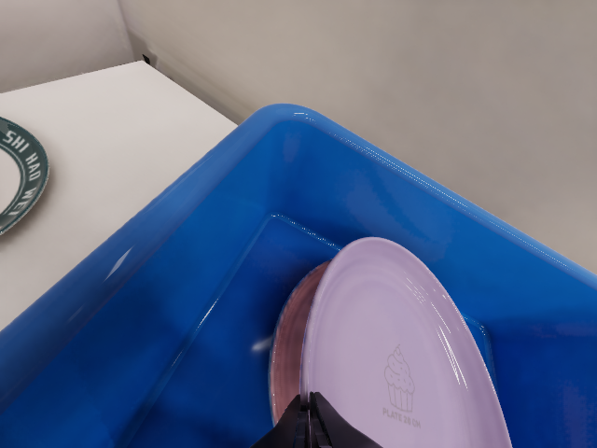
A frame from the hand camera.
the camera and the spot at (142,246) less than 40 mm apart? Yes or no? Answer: No.
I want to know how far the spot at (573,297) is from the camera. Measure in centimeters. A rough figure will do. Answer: 19 cm.
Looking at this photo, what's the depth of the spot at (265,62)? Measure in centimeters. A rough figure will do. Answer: 26 cm.
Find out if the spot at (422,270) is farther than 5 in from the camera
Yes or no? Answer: Yes.
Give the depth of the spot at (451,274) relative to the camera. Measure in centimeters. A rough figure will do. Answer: 23 cm.
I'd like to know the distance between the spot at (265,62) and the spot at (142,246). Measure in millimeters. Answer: 288 mm.
